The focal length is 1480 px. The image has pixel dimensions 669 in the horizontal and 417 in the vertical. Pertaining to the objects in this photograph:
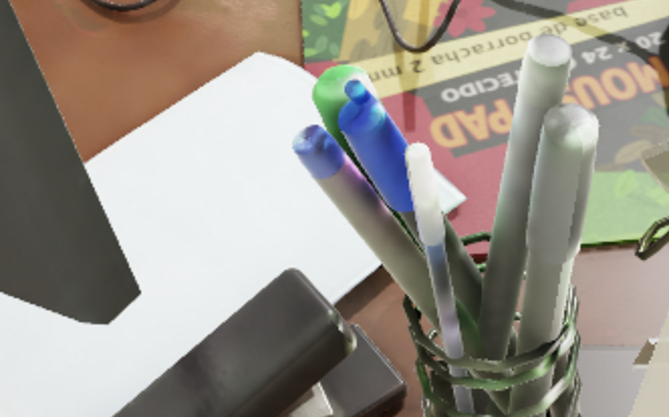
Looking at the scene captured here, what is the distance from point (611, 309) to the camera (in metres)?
0.44

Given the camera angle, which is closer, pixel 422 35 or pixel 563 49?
pixel 563 49

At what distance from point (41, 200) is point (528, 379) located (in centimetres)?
11.9

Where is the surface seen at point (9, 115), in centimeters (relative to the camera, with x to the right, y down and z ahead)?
(-6.2, -1.8, 28.6)

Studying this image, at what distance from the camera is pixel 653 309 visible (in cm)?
43.4

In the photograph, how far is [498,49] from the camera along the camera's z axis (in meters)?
0.51

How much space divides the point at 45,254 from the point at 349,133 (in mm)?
76

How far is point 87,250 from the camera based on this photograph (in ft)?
1.07

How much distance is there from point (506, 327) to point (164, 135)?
173 mm

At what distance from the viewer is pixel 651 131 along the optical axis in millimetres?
476

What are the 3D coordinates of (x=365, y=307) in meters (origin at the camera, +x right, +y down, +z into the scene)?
(0.009, 0.029, 0.444)

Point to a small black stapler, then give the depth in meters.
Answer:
(279,355), 0.376 meters

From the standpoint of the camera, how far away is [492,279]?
342 millimetres

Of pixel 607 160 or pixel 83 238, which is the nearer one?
pixel 83 238

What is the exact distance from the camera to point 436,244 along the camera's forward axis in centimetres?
30.2

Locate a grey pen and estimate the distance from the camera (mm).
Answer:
(565, 156), 276 mm

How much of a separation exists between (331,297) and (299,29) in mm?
127

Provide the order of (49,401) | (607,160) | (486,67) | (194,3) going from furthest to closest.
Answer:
(194,3) → (486,67) → (607,160) → (49,401)

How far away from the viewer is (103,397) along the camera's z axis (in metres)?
0.42
